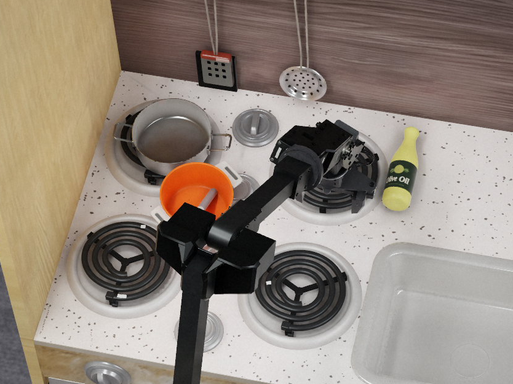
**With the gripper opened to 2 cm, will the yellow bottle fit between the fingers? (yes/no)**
no

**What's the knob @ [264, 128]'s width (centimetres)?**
6 cm

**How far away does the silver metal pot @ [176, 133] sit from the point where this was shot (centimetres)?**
266 cm

